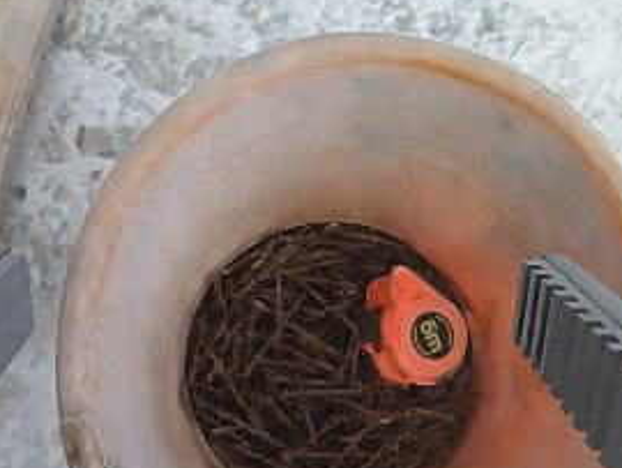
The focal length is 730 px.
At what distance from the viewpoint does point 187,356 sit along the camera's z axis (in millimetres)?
430

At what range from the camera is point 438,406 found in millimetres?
444

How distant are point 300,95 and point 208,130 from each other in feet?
0.152

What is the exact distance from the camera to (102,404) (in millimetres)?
262

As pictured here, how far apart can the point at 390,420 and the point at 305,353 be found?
0.067m

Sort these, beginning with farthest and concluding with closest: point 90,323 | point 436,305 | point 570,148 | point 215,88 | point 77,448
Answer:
1. point 436,305
2. point 570,148
3. point 215,88
4. point 90,323
5. point 77,448

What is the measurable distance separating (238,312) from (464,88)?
0.647ft

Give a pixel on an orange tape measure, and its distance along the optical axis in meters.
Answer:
(406,328), 0.418 meters

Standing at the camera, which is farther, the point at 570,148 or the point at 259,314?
the point at 259,314

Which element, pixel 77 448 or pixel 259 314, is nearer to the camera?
pixel 77 448

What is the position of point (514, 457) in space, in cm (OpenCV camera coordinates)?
(11.5, 12.5, 38.5)

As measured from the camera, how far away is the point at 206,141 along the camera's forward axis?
0.997 ft

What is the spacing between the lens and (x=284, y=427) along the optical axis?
427 millimetres

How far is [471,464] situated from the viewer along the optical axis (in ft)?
1.370

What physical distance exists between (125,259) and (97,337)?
1.46 inches

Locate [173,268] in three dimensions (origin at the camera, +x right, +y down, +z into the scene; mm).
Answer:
(-69, 17, 363)

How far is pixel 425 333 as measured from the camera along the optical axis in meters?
0.421

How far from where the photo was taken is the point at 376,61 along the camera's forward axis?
0.303 metres
